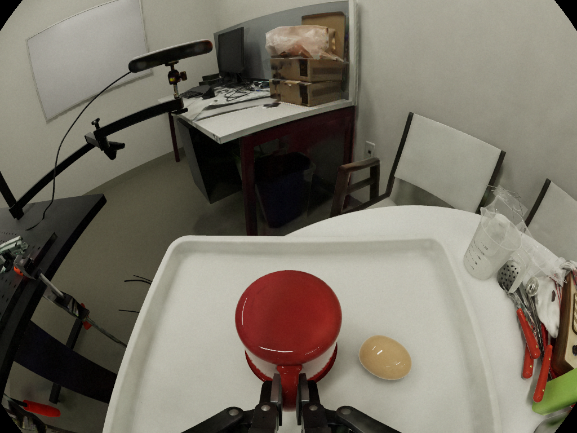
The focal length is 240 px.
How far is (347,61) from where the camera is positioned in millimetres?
988

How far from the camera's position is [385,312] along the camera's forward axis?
0.273 m

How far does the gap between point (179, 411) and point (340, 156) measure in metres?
1.497

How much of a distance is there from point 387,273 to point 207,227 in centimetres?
139.0

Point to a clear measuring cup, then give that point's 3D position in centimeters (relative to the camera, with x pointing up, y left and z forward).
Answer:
(488,239), at (-3.3, -28.1, 24.8)

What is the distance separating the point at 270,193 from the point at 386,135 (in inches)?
27.22

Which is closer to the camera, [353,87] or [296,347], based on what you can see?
[296,347]

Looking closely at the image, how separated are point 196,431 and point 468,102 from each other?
1121mm

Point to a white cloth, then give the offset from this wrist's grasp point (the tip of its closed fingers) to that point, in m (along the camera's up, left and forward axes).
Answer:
[544,288], offset (-0.001, -0.438, 0.074)

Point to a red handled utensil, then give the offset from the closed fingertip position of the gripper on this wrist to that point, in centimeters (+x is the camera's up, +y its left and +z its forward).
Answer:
[526,330], offset (-4.2, -34.3, 4.2)

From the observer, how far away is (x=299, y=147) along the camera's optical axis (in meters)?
1.798

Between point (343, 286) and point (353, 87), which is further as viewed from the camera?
point (353, 87)

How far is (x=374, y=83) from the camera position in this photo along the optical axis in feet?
3.300

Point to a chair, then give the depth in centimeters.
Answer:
(444, 147), 78.6 centimeters

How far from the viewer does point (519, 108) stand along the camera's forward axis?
501 mm

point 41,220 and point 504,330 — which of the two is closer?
point 504,330

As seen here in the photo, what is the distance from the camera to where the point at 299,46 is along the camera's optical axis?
2.962 feet

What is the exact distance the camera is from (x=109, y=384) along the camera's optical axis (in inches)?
12.53

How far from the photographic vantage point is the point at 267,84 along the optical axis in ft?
4.891

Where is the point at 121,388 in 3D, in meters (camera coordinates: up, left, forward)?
(-0.204, 0.198, 0.176)

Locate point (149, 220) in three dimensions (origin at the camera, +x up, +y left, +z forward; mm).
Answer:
(-33, 1087, 1624)

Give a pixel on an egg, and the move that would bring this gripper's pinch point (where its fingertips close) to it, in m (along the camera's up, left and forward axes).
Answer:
[387, 363], offset (-0.024, -0.098, 0.044)

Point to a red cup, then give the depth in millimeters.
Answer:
[309, 313], 155 millimeters
